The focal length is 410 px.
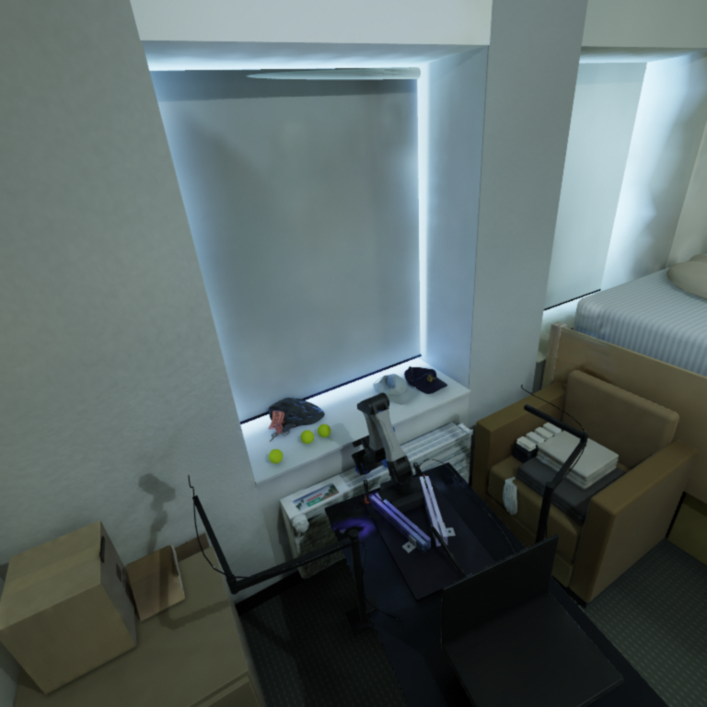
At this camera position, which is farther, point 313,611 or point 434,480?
point 313,611

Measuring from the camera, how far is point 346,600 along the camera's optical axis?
2092 mm

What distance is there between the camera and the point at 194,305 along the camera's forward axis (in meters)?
1.400

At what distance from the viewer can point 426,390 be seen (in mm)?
2297

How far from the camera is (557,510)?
192.4 centimetres

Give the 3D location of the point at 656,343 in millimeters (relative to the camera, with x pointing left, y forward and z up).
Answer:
(-1472, 2003, 47)

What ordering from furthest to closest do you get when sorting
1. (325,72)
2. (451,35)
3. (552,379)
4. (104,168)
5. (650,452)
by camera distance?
1. (552,379)
2. (650,452)
3. (325,72)
4. (451,35)
5. (104,168)

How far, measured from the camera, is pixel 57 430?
52.56 inches

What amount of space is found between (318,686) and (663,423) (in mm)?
1934

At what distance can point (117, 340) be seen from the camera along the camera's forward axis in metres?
1.322

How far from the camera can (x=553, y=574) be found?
1998mm

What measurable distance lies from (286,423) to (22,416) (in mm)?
1082

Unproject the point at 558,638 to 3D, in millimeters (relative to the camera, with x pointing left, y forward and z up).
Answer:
(-541, 1092, -753)

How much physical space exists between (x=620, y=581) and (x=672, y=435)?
785 mm

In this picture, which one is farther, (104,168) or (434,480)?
(434,480)

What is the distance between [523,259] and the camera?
6.953 feet

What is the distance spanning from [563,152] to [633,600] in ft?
7.137
